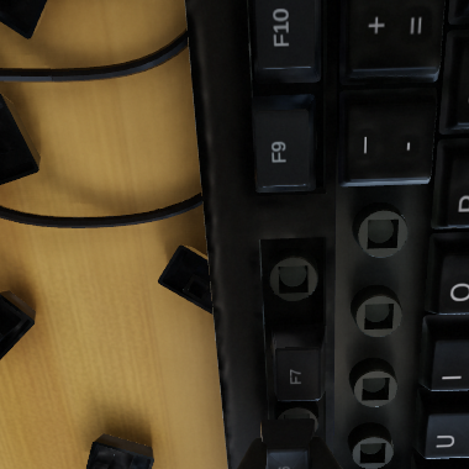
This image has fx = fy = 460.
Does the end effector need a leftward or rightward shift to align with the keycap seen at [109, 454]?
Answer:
left
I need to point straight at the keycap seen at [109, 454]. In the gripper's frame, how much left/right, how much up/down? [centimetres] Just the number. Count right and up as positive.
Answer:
(-5.3, -2.5)
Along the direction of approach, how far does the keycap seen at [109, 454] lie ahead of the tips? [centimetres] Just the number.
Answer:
2.7
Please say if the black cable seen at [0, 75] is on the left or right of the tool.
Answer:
left
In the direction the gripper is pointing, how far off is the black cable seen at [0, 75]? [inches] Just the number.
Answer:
0.8
